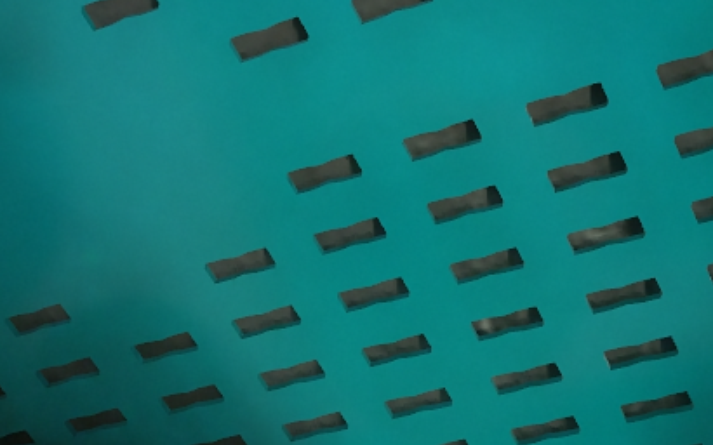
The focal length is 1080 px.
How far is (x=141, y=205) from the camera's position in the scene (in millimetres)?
139

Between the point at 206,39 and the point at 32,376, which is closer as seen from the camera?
the point at 206,39

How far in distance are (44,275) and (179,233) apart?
21 mm

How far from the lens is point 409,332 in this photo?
14.3 cm

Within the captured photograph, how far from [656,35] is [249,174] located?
0.169ft

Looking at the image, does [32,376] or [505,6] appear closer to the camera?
[505,6]

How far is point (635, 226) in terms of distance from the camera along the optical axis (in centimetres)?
13.5

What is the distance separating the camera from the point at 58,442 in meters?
0.159

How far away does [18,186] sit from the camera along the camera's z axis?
0.458 feet

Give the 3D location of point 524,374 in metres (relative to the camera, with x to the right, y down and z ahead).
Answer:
(0.023, 0.021, 0.147)

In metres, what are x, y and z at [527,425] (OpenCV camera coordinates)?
(0.023, 0.028, 0.147)

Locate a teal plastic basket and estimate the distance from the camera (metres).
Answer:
(176, 122), 0.133 metres

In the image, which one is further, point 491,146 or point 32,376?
point 32,376

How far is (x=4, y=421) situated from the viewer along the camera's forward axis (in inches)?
6.23

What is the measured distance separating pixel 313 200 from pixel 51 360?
47 millimetres

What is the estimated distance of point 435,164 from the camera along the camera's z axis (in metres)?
0.131

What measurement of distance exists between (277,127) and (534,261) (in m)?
0.036

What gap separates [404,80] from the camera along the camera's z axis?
0.127 m
